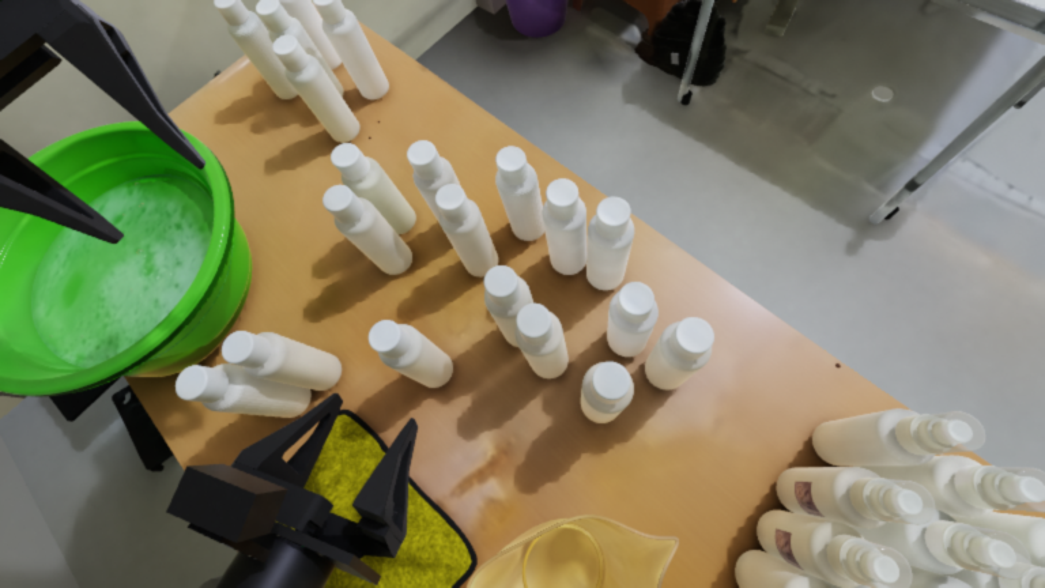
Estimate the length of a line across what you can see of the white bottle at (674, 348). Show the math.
Real span: about 3.6 cm
Opposite edges: (661, 334), (697, 371)
Span in pixels = sqrt((697 - 661)^2 + (371 - 334)^2) = 52 px
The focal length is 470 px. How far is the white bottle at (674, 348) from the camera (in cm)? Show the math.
Distance from the camera = focal length * real span / span in pixels = 470 * 3.6 / 52 = 32.5 cm
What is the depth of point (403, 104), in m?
0.591
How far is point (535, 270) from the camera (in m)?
0.492
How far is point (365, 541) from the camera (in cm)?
32.0
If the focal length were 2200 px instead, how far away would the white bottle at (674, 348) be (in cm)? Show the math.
Distance from the camera = focal length * real span / span in pixels = 2200 * 3.6 / 52 = 152.3 cm
